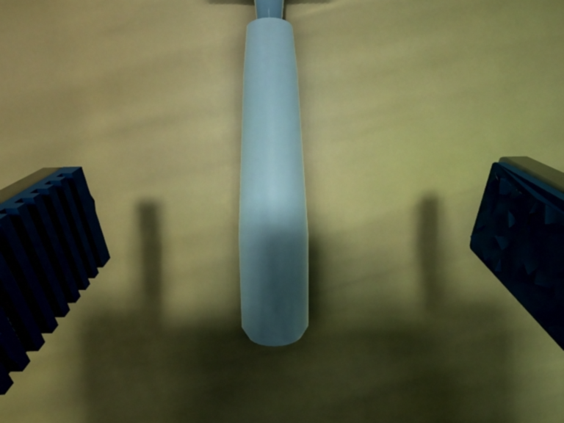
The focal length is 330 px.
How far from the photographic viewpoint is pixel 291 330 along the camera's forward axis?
0.100m

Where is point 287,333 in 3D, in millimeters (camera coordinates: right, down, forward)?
(2, 36, 99)

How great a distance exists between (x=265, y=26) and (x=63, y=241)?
76 mm

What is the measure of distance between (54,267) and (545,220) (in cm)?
9.0

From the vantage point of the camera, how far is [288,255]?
9.7 centimetres

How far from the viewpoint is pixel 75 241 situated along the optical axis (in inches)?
2.80

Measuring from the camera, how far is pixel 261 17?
98 millimetres

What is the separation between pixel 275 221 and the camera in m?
0.095

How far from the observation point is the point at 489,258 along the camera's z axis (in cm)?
7.3

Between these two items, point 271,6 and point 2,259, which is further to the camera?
point 271,6

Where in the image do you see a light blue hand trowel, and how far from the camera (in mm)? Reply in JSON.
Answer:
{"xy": [264, 302], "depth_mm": 98}

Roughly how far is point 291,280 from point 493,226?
5.3cm

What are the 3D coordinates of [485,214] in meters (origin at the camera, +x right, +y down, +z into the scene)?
(0.045, 0.001, 0.074)

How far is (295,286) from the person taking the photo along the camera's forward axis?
99 millimetres

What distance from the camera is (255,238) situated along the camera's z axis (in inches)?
3.81

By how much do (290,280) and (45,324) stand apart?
0.059 m

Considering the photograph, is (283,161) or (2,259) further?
(283,161)

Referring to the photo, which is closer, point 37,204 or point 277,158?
point 37,204
